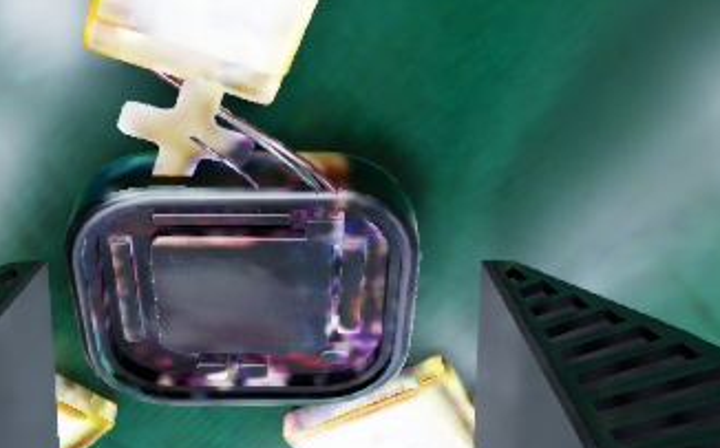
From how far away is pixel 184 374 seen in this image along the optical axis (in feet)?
0.427

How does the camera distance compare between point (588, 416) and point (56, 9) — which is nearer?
point (588, 416)

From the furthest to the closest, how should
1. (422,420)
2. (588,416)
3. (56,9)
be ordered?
(422,420) > (56,9) > (588,416)

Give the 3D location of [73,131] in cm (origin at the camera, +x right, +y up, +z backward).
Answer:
(-3.7, 1.2, -11.0)

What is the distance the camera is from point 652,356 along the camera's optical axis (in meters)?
0.089

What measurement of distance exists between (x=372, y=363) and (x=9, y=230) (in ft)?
0.180

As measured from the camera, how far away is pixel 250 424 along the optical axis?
15.1 centimetres

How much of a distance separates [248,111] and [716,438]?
0.064 m

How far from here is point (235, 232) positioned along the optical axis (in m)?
0.112

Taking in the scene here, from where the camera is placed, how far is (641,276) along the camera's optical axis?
0.133 metres

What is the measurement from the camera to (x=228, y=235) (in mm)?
111

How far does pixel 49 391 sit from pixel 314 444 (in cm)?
4.9

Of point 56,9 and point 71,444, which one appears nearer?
point 56,9

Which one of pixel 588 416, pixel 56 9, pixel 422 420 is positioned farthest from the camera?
pixel 422 420

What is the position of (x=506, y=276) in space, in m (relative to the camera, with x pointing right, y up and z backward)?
(0.017, -0.006, -0.106)

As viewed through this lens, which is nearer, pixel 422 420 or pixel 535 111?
pixel 535 111

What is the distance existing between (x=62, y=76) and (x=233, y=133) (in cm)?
2.3

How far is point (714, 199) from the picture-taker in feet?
0.405

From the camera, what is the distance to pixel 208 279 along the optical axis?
11.5 cm

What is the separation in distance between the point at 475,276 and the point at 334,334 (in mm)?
23

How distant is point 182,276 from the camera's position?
0.115 metres

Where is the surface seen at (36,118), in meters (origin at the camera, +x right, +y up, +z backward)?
(-0.042, 0.014, -0.109)

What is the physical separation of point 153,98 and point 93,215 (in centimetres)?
1.6
